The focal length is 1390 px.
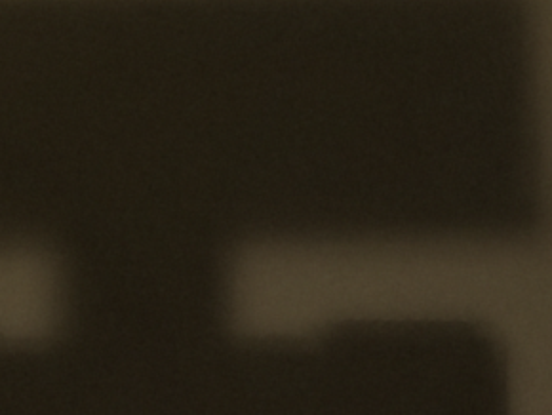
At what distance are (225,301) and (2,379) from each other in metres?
0.029

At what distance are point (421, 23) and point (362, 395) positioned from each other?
0.164 feet

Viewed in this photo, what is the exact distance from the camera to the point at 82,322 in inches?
6.79

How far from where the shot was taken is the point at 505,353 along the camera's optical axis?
175mm

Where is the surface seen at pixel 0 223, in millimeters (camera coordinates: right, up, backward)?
(-35, -2, -175)

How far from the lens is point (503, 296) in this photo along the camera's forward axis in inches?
6.96

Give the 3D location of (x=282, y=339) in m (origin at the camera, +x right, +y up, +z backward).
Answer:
(0.001, -0.016, -0.174)

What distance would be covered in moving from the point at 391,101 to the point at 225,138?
0.072 feet

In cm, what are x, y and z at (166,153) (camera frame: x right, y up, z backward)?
(-1.4, 0.7, -17.9)

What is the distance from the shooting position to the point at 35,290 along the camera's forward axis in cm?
17.3

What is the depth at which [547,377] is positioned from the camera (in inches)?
6.86

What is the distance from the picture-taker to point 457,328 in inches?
6.90

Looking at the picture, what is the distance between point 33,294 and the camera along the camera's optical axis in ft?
0.568

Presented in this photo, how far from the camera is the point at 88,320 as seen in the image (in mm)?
173

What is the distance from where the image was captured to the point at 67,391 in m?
0.170

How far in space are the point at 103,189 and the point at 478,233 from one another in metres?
0.048
